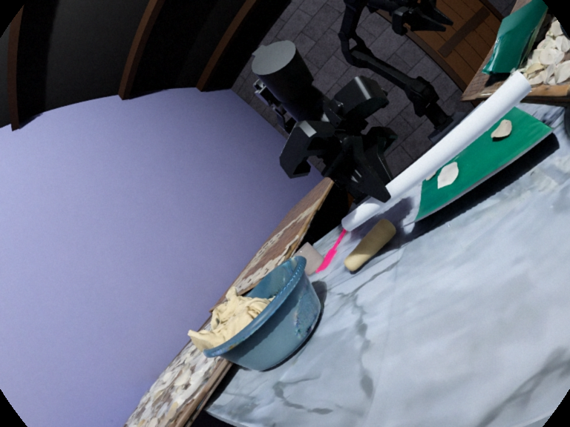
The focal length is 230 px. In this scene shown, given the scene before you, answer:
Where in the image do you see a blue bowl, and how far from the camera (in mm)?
(267, 332), 253 mm

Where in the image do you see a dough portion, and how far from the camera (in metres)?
(354, 259), 0.345 metres

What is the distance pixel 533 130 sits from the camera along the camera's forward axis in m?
0.16

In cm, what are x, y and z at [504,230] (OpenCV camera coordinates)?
(19.8, 1.6, 14.1)

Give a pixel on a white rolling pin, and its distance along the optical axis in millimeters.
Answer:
(503, 96), 109 millimeters

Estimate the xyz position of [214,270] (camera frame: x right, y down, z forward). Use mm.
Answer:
(-355, 285, 1096)

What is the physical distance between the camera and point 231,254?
121.6 cm

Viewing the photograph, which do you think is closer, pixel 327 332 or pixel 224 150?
pixel 327 332

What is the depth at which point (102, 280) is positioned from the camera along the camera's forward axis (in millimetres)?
721

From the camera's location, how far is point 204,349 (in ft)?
0.92

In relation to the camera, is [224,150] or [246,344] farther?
[224,150]

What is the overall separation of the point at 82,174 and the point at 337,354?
1357mm

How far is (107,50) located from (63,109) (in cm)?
50.0

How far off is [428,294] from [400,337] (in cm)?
4.9

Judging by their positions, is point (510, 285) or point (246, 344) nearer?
point (510, 285)

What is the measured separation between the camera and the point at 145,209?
1.04 m

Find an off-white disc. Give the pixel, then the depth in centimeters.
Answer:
(450, 170), 31.3 centimeters

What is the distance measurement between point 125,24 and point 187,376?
1.85m

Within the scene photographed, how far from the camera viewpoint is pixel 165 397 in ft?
1.28

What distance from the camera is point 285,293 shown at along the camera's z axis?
26.2 cm

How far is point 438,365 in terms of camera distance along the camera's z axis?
0.363ft
